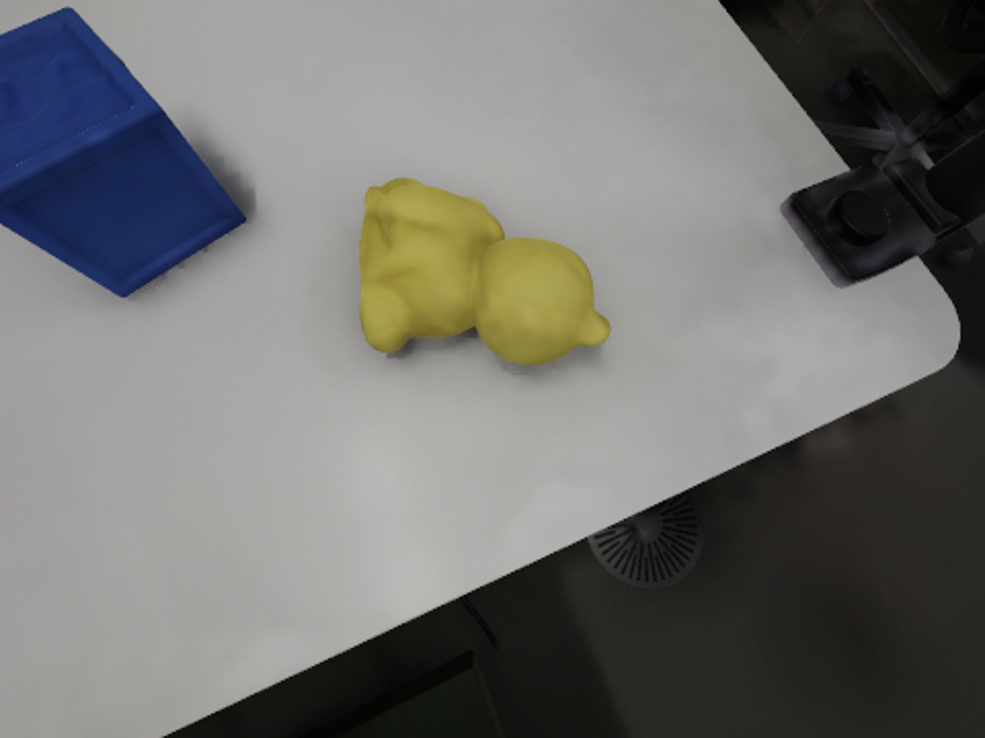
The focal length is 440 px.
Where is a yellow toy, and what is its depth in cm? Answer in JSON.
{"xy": [477, 281], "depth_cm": 14.7}
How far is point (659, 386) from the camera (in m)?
0.170
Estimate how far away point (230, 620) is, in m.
0.137
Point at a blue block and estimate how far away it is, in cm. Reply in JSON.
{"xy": [31, 126], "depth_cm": 12.6}
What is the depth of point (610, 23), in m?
0.232
